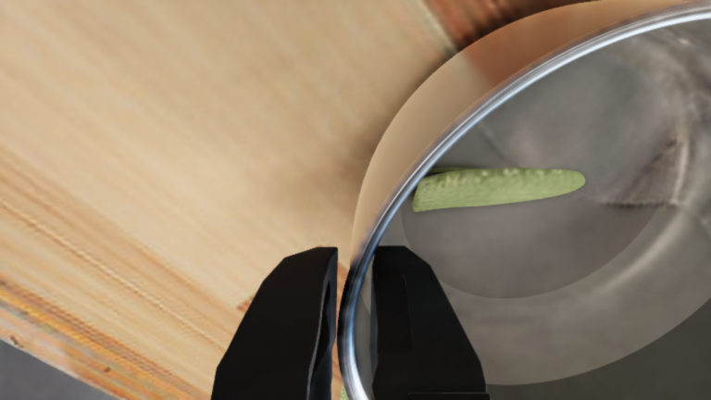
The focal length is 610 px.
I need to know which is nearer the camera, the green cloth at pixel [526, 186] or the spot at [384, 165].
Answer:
The spot at [384, 165], I think.
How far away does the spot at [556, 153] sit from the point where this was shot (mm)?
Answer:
Depth: 158 millimeters.
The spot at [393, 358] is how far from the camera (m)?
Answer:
Roughly 0.093 meters from the viewpoint.
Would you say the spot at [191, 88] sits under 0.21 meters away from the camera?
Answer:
yes
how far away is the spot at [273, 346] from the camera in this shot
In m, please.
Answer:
Somewhere near 0.092 meters.
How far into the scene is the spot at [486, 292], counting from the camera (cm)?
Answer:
Its depth is about 17.9 centimeters.
